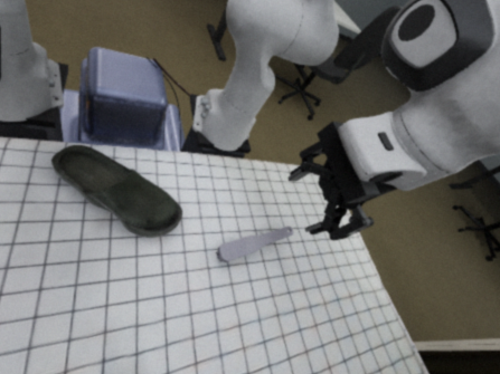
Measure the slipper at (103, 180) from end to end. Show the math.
True size ≈ 27.8 cm
Edges: (59, 150), (174, 229)
Apparent size = √((174 - 59)² + (229 - 150)²) = 140 px
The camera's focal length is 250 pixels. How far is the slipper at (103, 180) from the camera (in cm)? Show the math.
Depth = focal length · true size / apparent size = 250 · 27.8 / 140 = 49.6 cm
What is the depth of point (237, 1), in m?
0.436
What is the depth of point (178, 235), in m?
0.530
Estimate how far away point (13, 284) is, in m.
0.376
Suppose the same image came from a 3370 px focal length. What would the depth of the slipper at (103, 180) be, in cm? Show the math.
Depth = focal length · true size / apparent size = 3370 · 27.8 / 140 = 669.2 cm
